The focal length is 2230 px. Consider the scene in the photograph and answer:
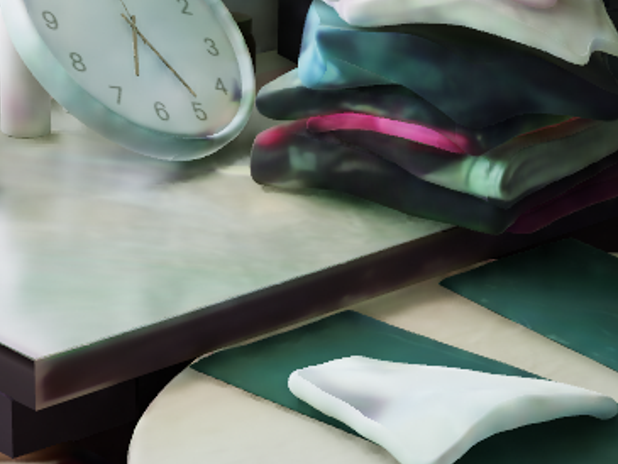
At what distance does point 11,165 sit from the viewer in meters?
2.33

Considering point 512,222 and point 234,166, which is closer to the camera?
point 512,222

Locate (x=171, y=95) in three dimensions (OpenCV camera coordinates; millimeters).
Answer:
(-144, -144, 2363)

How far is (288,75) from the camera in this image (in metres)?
2.24

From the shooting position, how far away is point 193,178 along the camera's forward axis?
7.553 feet

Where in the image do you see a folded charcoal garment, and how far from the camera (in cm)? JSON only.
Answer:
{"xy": [276, 151], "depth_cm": 225.6}

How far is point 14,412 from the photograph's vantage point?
1.90m

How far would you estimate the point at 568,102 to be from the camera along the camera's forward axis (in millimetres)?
2119

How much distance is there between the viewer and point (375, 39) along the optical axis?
2.09 m

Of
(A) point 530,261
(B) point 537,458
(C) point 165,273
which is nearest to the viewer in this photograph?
(B) point 537,458

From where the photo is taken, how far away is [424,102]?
2120 millimetres

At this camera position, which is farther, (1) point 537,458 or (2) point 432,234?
(2) point 432,234

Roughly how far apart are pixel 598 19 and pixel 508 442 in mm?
512

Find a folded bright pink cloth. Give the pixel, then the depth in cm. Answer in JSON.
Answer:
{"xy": [375, 124], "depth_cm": 215.9}

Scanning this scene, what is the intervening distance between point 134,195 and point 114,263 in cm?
19.0

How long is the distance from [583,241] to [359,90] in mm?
346

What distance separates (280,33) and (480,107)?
0.69m

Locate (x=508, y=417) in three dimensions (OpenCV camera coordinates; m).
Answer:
(0.160, 0.149, 1.785)

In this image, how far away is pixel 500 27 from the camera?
2.08m
